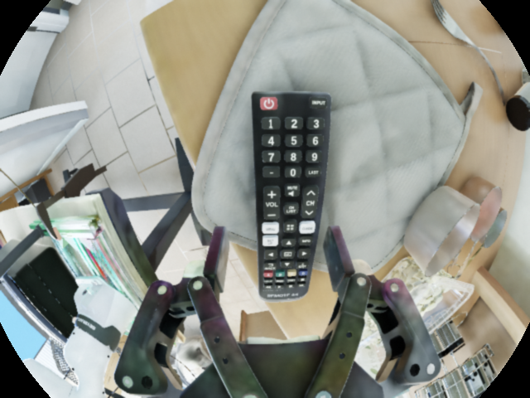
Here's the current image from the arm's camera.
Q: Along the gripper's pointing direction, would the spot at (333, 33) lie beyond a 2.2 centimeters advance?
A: yes
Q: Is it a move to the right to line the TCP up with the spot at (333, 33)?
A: yes
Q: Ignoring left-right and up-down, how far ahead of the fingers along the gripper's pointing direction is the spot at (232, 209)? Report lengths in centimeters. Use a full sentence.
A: Projected onto the approach axis, the distance from the fingertips to the spot at (232, 209) comes to 1.9 centimeters.
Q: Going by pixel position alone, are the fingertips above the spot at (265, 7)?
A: No.
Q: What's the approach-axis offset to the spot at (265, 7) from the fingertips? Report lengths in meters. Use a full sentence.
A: In the gripper's forward direction, the gap from the tips to the spot at (265, 7) measures 0.050 meters.
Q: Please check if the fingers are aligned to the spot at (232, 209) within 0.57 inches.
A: no
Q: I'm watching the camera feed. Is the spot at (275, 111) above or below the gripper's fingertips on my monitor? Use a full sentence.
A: In the image, the spot at (275, 111) is above the gripper's fingertips.
